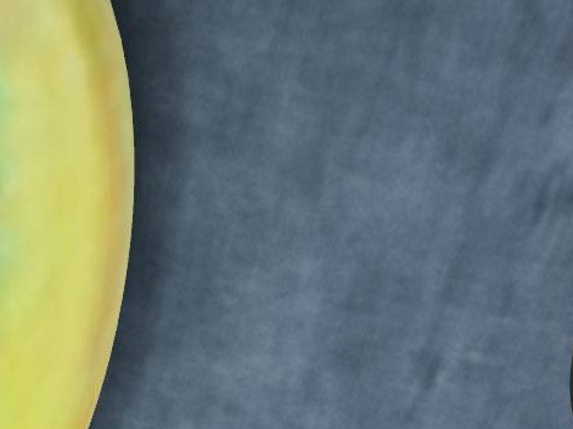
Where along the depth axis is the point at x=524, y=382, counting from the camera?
26.4 centimeters
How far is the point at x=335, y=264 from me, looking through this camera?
25.1 centimeters
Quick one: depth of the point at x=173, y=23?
22.8 centimeters
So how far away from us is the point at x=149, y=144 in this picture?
23.8 centimeters
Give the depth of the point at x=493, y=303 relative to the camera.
25.6 centimeters
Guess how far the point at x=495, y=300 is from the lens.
25.6 centimeters
